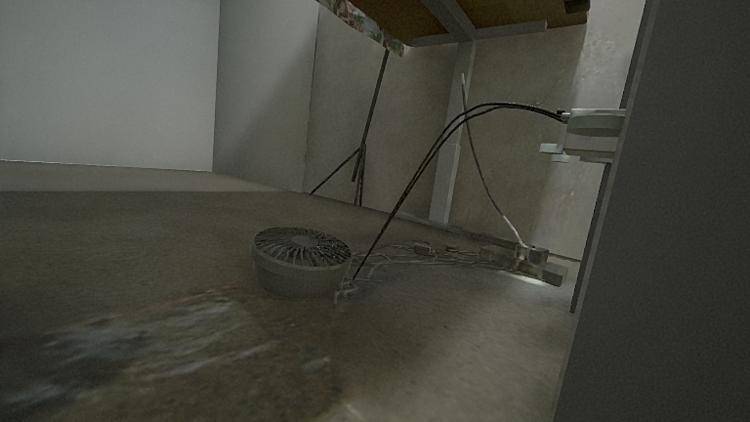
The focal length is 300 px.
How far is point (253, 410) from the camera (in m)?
0.31
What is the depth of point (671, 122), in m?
0.20
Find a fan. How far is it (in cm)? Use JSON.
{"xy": [322, 264], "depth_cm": 60.5}
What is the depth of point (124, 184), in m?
1.52
